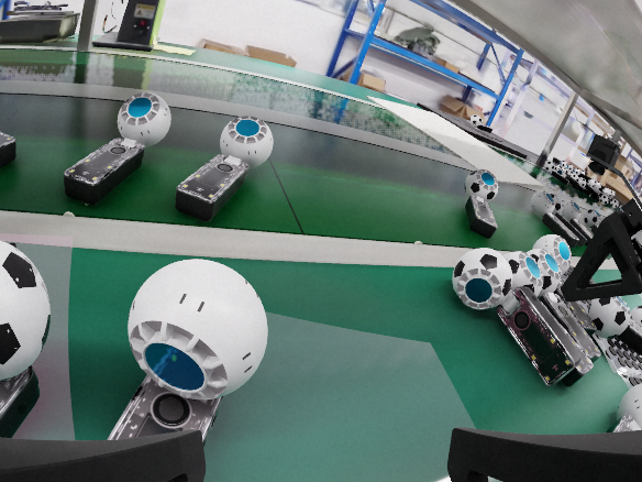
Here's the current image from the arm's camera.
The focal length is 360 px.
1. How far away from the viewer does the soccer ball fan at (543, 349) sit?
A) 565 millimeters
B) 300 millimeters
B) 300 millimeters
2. How far away from the viewer does the spot at (197, 112) sit?
A) 578 millimeters
B) 1019 millimeters
C) 1797 millimeters
A) 578 millimeters
3. How far away from the viewer does the spot at (612, 313) sit?
A) 353 millimeters
B) 732 millimeters
A) 353 millimeters
4. How far away from the viewer does the spot at (245, 311) sit?
A) 53 millimeters
B) 87 millimeters
C) 32 millimeters
D) 143 millimeters
D) 143 millimeters
5. How far away from the viewer does the spot at (93, 357) sit?
A) 183 millimeters
B) 85 millimeters
A) 183 millimeters
